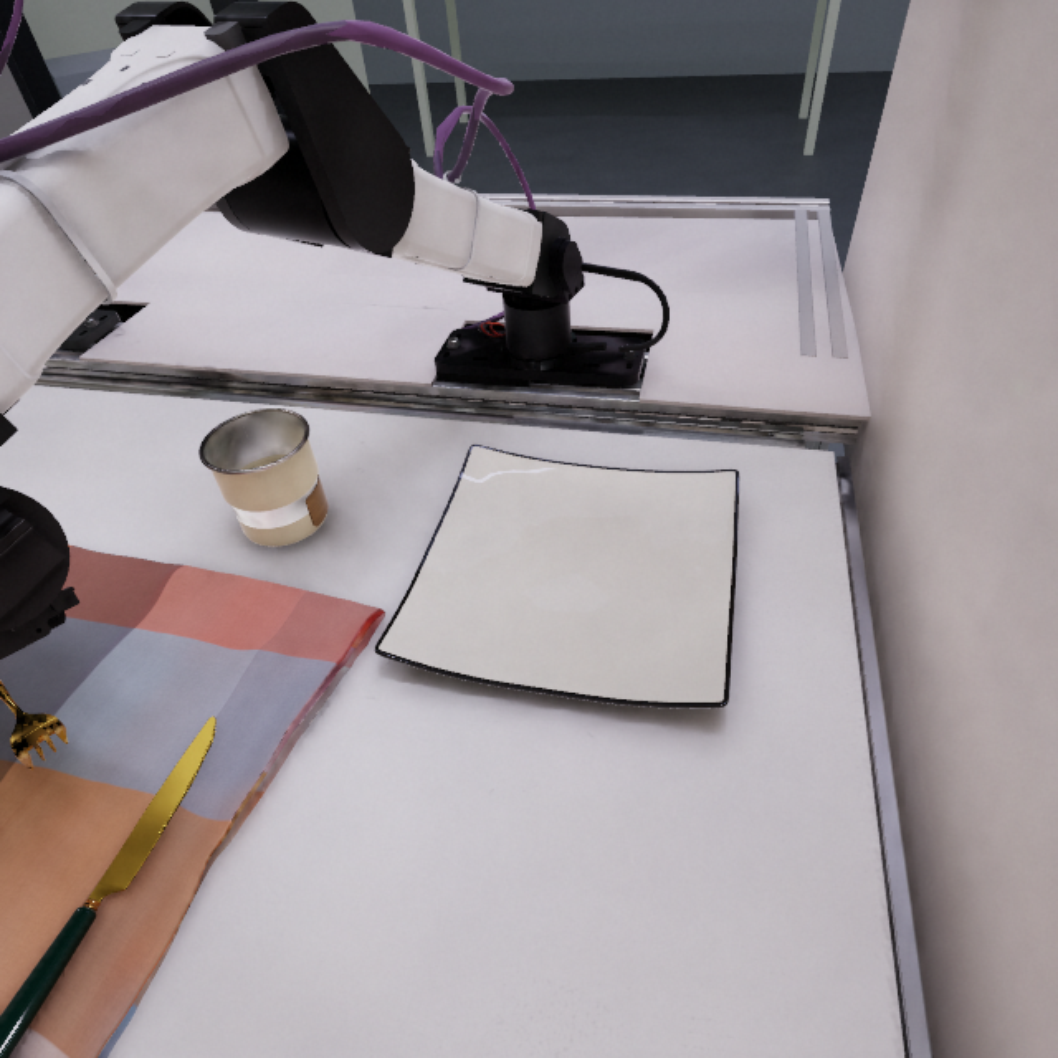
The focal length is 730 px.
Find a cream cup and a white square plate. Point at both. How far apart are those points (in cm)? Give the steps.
Cream cup: at (252, 463), depth ≈ 58.3 cm
White square plate: at (514, 582), depth ≈ 51.3 cm
Offset in the image plane ≈ 22.9 cm
Depth offset = 58.3 − 51.3 = 7.0 cm
Total distance = √(offset in the image plane² + depth offset²) = √(22.9² + 7.0²) = 23.9 cm
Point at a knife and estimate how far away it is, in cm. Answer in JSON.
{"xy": [134, 853], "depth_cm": 38.9}
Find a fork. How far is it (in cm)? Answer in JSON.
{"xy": [22, 743], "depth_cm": 38.2}
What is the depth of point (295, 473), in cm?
53.1
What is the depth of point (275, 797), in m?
0.414
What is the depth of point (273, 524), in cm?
54.8
